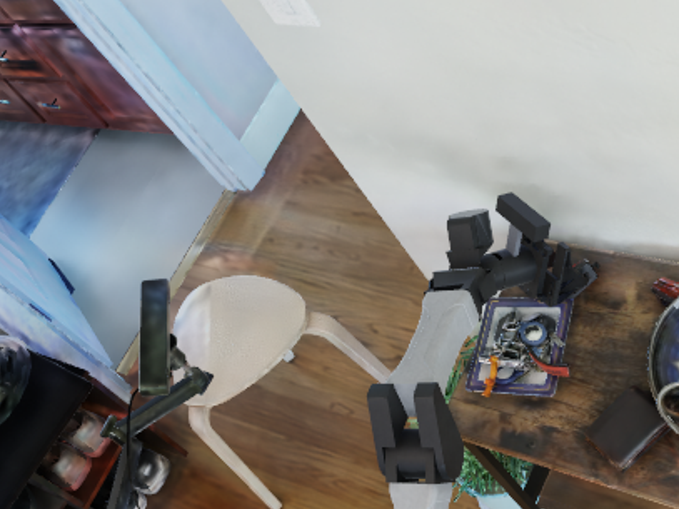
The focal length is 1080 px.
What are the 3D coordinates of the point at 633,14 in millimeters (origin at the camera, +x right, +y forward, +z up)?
(320, 1194, 262)

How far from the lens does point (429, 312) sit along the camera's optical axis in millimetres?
1419

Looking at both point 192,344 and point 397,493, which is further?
point 192,344

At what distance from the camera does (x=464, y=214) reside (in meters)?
1.528

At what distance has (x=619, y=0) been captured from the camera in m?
1.185

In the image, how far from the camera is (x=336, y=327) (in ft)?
7.738

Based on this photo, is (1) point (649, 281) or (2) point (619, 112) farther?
(1) point (649, 281)

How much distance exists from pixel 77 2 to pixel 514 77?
65.32 inches

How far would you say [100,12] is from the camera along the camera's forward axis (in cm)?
276.2

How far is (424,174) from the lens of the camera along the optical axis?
174.9 centimetres

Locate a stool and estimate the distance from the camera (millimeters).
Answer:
[227,347], 2358 millimeters

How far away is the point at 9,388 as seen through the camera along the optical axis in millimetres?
2514

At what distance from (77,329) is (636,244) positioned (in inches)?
74.40

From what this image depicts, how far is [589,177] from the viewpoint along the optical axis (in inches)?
59.95

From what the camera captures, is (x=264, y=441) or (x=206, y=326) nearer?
(x=206, y=326)

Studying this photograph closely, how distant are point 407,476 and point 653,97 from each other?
0.544 meters

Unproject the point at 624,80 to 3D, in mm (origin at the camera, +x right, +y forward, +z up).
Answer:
(339, 1300, 206)

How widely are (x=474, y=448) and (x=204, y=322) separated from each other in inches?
36.95
